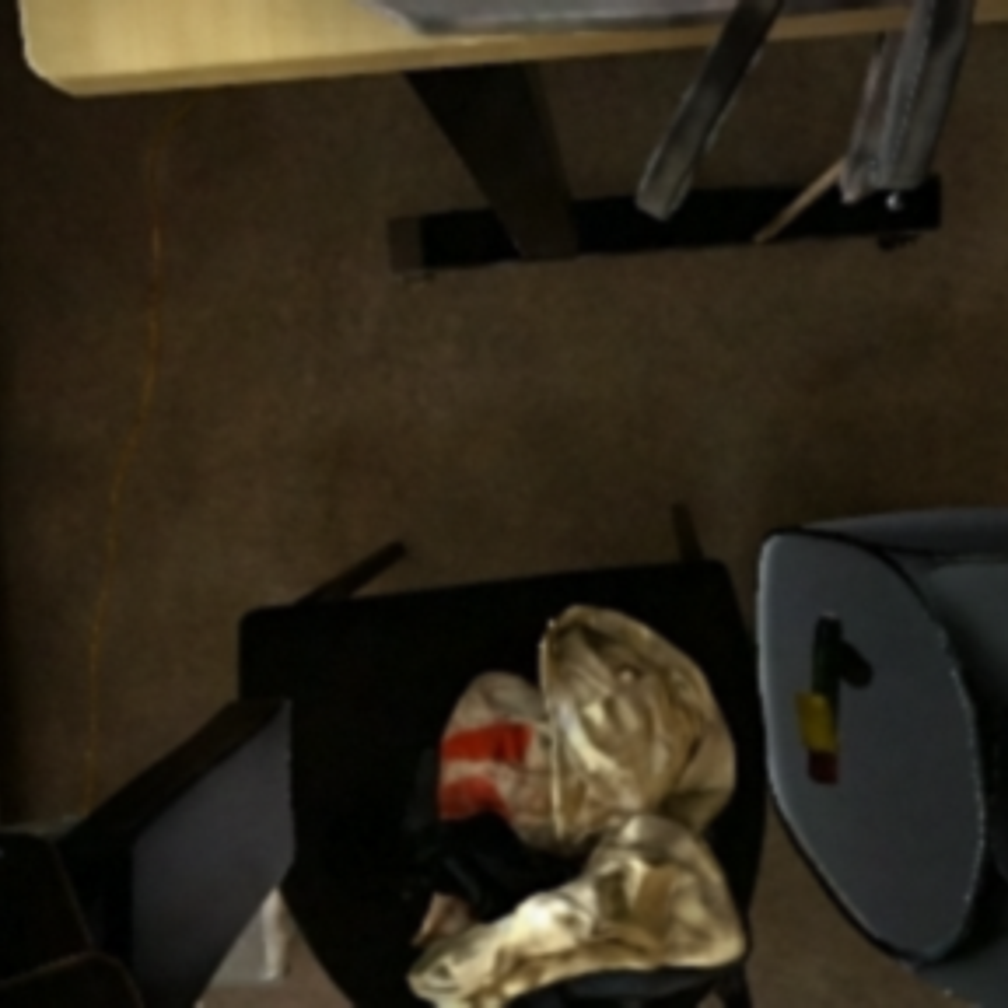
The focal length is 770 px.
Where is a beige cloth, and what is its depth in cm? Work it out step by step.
Location: (659, 736)
Edge pixels: (558, 616), (578, 972)
Size in the image = sqrt((578 - 558)**2 + (972 - 616)**2) = 357 px
Real size ~ 25.2 cm
Depth = focal length * real size / size in the image = 770 * 25.2 / 357 = 54.4 cm
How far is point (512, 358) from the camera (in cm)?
110.8
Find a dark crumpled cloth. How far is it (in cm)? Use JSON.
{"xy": [477, 845], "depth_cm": 55.2}
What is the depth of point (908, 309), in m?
1.06
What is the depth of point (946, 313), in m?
1.05
